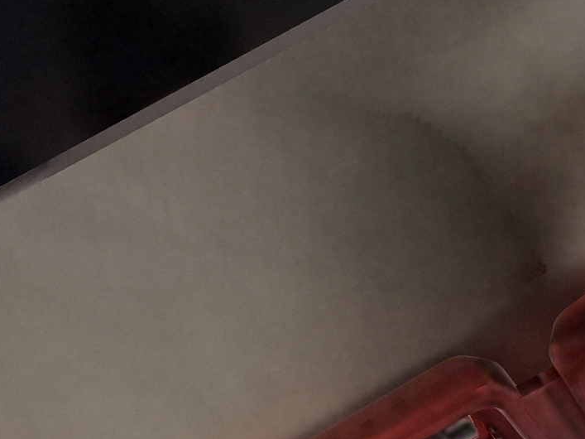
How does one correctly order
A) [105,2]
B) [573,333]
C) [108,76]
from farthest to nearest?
[108,76]
[105,2]
[573,333]

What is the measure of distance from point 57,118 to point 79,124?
31 millimetres

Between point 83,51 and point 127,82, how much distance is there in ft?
0.24

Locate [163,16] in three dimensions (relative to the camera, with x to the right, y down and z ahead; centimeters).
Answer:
(-18.2, -28.7, 79.7)

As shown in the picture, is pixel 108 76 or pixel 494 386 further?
pixel 108 76

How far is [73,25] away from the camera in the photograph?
0.78 meters

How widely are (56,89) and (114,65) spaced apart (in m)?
0.09

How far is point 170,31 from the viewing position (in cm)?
80.9

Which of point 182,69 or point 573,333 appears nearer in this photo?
point 573,333

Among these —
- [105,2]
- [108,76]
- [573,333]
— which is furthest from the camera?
[108,76]

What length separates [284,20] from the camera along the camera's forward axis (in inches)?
32.62

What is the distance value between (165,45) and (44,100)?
0.20 metres

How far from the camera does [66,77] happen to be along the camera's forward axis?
816 millimetres

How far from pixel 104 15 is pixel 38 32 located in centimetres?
9.4

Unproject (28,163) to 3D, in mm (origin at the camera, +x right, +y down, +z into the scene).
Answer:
(-410, -87, 872)

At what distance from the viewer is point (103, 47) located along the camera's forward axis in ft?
2.64

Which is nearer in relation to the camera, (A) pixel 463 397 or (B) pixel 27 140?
(A) pixel 463 397

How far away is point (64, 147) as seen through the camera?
86.9 centimetres

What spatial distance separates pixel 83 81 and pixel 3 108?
4.91 inches

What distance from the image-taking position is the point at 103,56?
810mm

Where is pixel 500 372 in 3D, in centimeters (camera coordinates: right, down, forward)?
(5.5, 4.0, 15.0)

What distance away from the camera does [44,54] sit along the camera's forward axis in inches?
31.30

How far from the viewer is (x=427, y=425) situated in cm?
14.7
